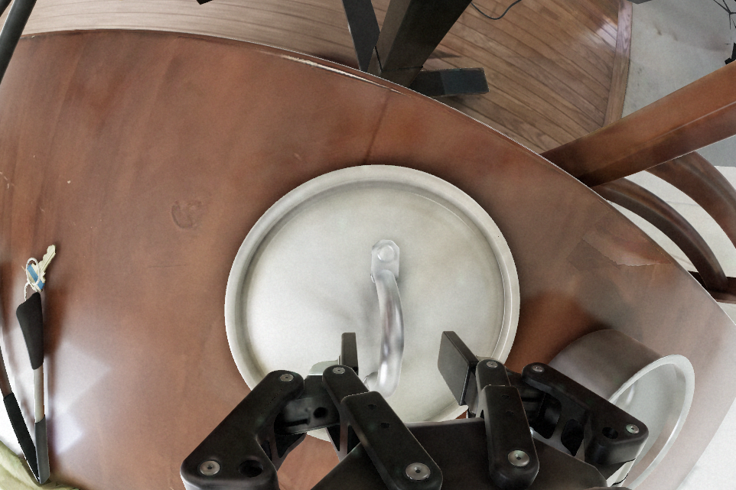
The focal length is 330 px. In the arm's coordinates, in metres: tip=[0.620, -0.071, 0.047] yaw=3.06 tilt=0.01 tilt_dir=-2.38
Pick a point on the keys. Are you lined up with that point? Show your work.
Keys: pixel (34, 274)
Spot straight below the gripper: (388, 325)
Offset right in the picture ≈ -0.281 m
Offset up in the picture ≈ 0.028 m
Picture right, in the arm's axes = (cos(yaw), sin(yaw)) = (cos(3.06), sin(3.06)) = (-0.997, 0.082)
Picture up, in the arm's axes = (-sin(yaw), cos(yaw)) = (-0.082, -0.997)
Move = offset right · picture right + offset up · picture up = -0.281 · (-0.997, 0.082) + 0.028 · (-0.082, -0.997) = (0.278, -0.051) m
Target = tip + move = (0.620, -0.071) + (0.278, -0.051) = (0.898, -0.122) m
Distance to move = √(0.278² + (-0.051)²) = 0.283 m
Lined up (within 0.02 m)? 0.283 ≥ 0.02, so no
